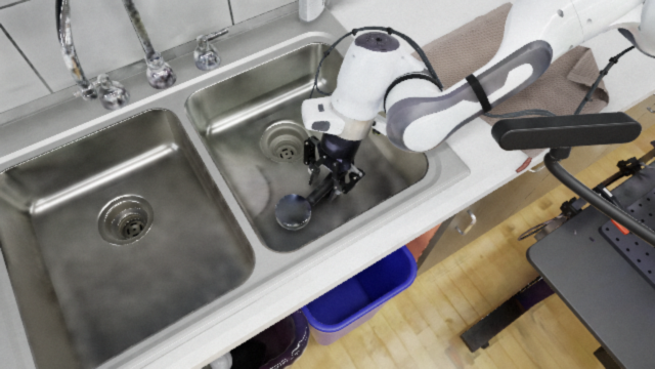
The tap spout at (61, 5) has a depth from the camera of 56.8 centimetres.
Of pixel (402, 221) and pixel (542, 80), the more distant from the viewpoint is pixel (542, 80).
The distance of the tap spout at (61, 5) from pixel (164, 359) is about 51.3 centimetres.
